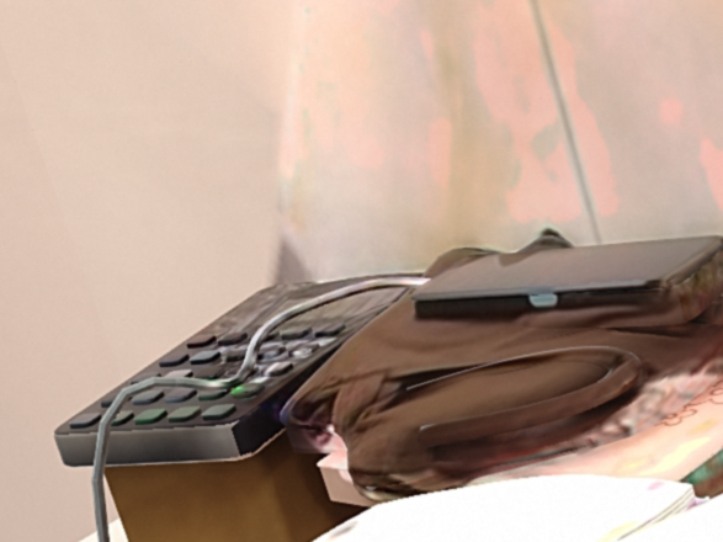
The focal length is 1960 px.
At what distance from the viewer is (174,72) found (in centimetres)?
132.0

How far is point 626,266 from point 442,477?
0.146 meters

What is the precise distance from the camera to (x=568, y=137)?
1042 millimetres

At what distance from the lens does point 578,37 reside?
100.7cm

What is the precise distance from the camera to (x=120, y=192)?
144.2cm

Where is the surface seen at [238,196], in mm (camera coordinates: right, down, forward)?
(-82, -49, 1319)

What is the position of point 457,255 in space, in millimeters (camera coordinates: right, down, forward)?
(55, -9, 1119)

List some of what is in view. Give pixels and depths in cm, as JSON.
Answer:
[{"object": "brown cloth", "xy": [431, 439], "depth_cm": 88.3}, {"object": "black flat box", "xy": [601, 285], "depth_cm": 94.5}]

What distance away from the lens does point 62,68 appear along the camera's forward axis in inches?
56.51

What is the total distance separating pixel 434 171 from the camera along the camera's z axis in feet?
3.752

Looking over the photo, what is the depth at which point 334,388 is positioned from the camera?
99.9cm

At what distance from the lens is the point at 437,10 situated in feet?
3.561
